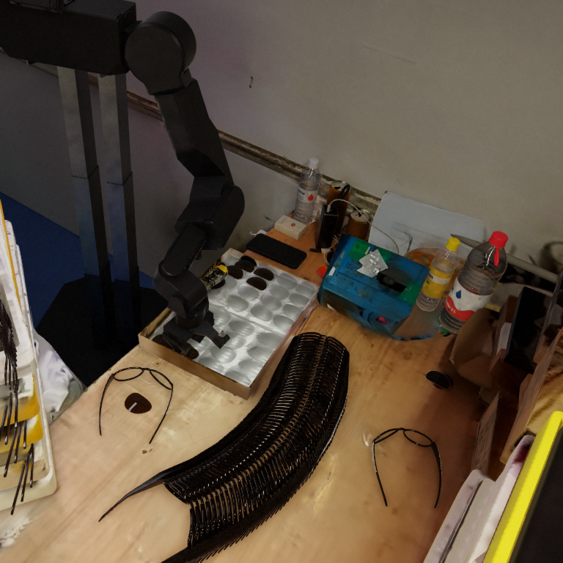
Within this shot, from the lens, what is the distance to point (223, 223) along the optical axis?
120.5 centimetres

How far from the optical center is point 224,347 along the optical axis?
127.2cm

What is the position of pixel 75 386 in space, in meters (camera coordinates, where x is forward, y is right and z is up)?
(1.123, -0.439, -0.224)

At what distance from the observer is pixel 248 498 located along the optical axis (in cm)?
97.3

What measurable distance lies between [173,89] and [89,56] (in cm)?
17.5

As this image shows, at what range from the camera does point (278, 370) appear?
4.014ft

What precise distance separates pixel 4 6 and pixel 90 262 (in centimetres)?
74.6

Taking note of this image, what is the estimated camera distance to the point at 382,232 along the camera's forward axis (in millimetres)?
1604

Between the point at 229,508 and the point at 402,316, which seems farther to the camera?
the point at 402,316

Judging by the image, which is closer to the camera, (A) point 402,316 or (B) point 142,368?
(B) point 142,368

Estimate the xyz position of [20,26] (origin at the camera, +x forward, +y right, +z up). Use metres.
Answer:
(1.026, -0.507, 0.496)

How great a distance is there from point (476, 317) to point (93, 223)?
1068mm

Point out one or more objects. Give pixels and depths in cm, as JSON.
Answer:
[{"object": "large water bottle", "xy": [473, 281], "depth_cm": 132.0}, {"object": "brown cardboard tray box", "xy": [162, 350], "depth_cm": 121.7}, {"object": "carton", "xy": [473, 339], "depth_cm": 129.1}, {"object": "blue box", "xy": [343, 278], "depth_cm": 138.9}, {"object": "clear water bottle", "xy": [303, 193], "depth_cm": 162.4}]

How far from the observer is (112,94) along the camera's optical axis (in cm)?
123.4

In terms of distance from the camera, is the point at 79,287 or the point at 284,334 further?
the point at 79,287

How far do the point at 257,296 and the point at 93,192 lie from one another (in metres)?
0.534

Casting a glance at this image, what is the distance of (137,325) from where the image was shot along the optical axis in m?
1.805

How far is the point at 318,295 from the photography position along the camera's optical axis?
4.649 ft
